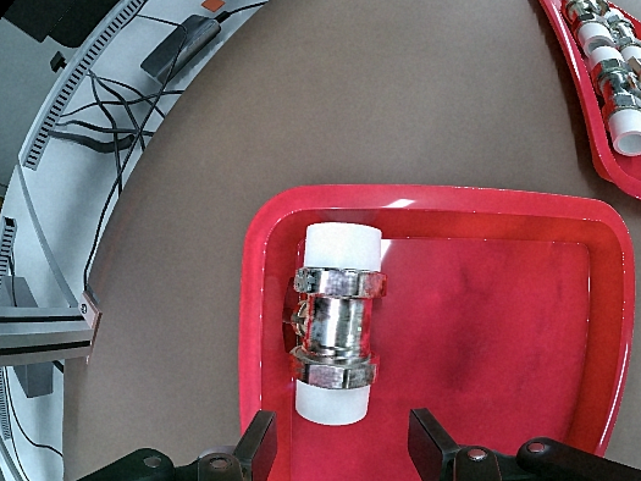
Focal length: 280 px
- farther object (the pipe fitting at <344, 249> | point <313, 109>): point <313, 109>
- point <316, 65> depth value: 21 centimeters
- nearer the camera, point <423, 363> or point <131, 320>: point <423, 363>
